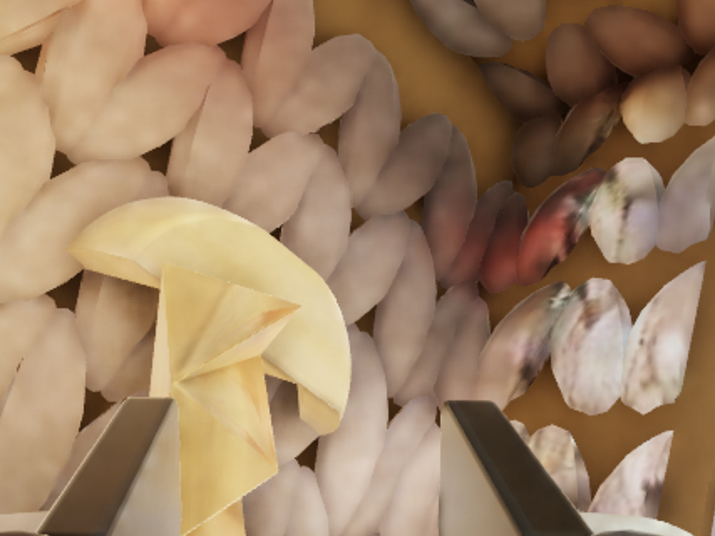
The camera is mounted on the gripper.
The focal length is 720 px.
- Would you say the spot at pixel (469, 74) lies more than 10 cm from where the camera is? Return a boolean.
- True
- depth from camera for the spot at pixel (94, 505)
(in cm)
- 6.9 cm.
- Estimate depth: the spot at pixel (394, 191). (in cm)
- 20.1 cm.
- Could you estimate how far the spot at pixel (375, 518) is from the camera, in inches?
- 7.0 in.
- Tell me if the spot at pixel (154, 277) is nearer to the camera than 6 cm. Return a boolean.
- False
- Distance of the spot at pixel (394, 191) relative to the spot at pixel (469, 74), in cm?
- 6.0 cm.
